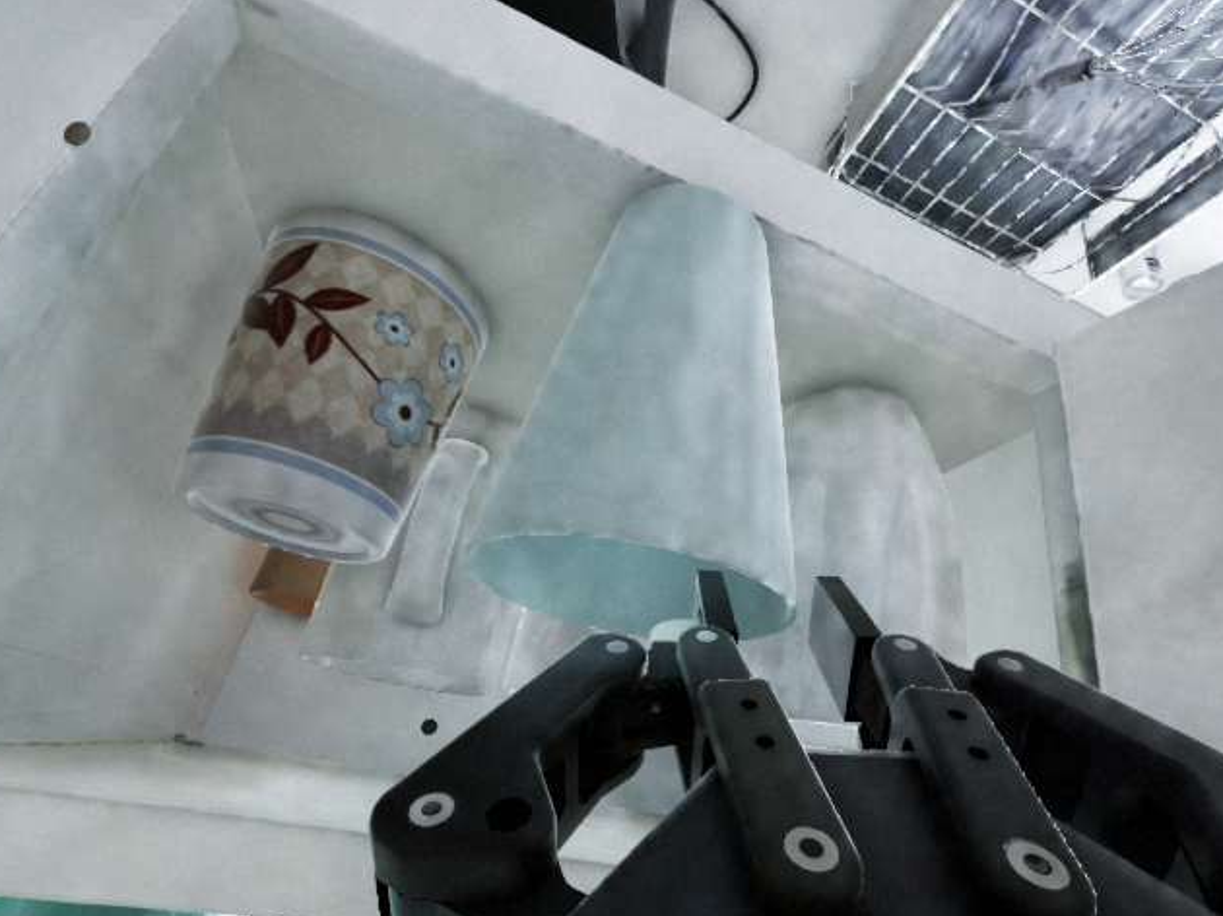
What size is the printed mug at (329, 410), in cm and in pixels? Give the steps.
Actual size ≈ 13.2 cm
Edges: (275, 547), (400, 233)
Size in the image = √((400 − 275)² + (547 − 233)²) = 338 px
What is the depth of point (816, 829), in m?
0.071
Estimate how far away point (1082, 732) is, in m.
0.103
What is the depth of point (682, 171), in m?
0.192
